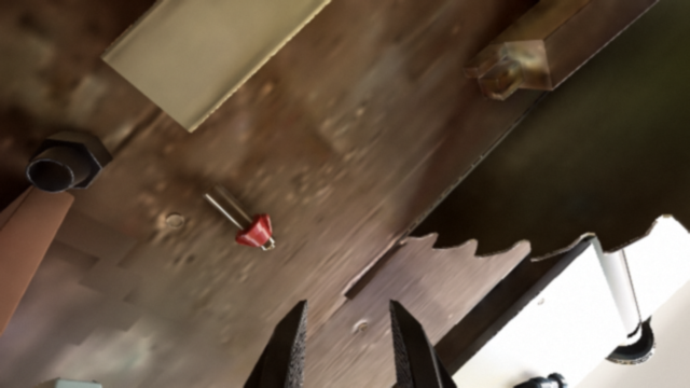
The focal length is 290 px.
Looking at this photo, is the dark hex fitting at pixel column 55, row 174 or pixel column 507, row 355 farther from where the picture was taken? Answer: Pixel column 507, row 355
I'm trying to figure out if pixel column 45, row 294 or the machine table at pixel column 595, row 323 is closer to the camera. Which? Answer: Pixel column 45, row 294
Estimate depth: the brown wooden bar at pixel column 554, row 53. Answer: 16.6 centimetres
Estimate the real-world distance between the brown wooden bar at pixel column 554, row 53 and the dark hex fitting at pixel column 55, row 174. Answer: 26.1 centimetres
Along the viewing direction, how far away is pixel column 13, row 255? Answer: 10.0 centimetres
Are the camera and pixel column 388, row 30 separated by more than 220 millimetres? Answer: No
